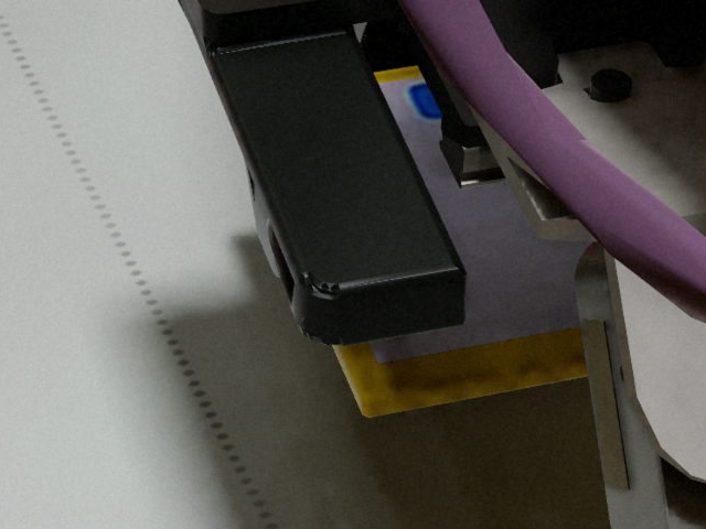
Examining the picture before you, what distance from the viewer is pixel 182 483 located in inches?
20.70

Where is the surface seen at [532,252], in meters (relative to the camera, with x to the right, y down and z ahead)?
(0.029, -0.002, 0.512)

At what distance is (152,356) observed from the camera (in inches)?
21.63

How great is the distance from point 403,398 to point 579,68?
4.05 inches

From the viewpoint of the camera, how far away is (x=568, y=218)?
0.37 meters

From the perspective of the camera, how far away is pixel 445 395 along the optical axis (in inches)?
19.25

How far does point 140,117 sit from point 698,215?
26.1 cm

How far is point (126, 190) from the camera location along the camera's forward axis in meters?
0.58

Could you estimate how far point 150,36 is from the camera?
2.035 feet

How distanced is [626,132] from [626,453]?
3.8 cm

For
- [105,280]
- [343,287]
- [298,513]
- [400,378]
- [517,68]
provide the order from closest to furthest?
[517,68] → [343,287] → [400,378] → [298,513] → [105,280]

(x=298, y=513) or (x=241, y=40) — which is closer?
(x=241, y=40)

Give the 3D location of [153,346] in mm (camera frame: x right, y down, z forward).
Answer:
(-35, 14, 551)

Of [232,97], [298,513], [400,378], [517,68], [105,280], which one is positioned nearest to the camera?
[517,68]

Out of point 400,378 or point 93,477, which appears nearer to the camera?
point 400,378

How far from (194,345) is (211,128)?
0.202ft

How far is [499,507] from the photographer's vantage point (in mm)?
524

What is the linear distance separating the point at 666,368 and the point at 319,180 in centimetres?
7.4

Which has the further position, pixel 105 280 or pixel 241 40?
pixel 105 280

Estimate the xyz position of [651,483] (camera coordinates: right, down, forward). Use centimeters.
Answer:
(3.4, 2.5, 36.2)

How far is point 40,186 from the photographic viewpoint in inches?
22.98

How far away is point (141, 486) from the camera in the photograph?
52.5cm

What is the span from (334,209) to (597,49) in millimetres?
39
